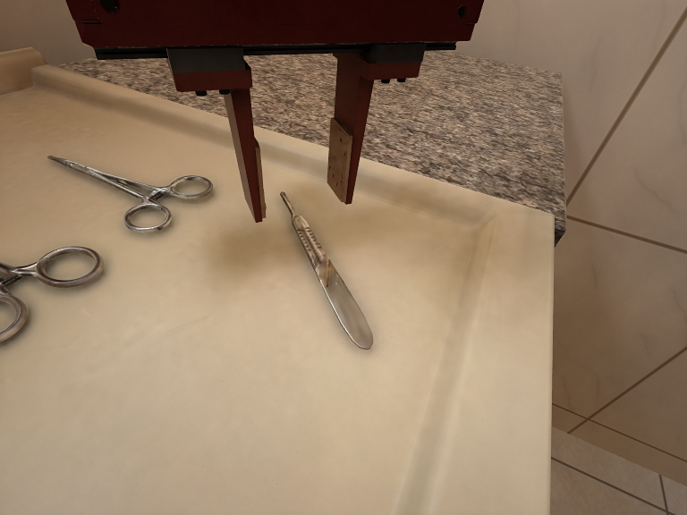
The range from the camera to the silver ring handled forceps near (157, 193) is 22.6 cm.
In camera coordinates, pixel (173, 63) has a depth of 11.1 cm.
Measured in 3D, the distance from the silver ring handled forceps near (157, 193) to the silver scalpel handle near (339, 291) is 14.1 cm.
Pixel (458, 94) has a depth from the camera of 41.3 cm.
The depth of the silver scalpel handle near (339, 291) is 17.9 cm.
From the viewpoint of this photo, pixel (216, 367) is 14.7 cm away.
Measured from the camera, the closer of pixel (523, 19) and pixel (648, 294) is pixel (523, 19).
